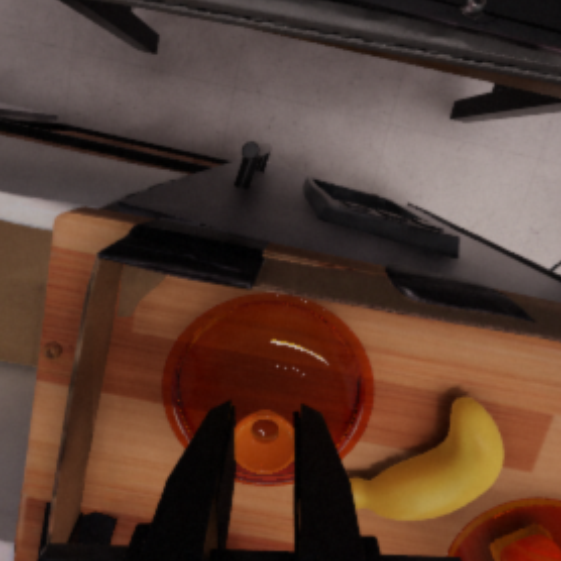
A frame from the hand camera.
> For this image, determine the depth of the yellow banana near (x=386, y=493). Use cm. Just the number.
16.5
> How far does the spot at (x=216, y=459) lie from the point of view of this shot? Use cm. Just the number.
11.0
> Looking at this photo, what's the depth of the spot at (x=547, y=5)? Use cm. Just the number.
7.4
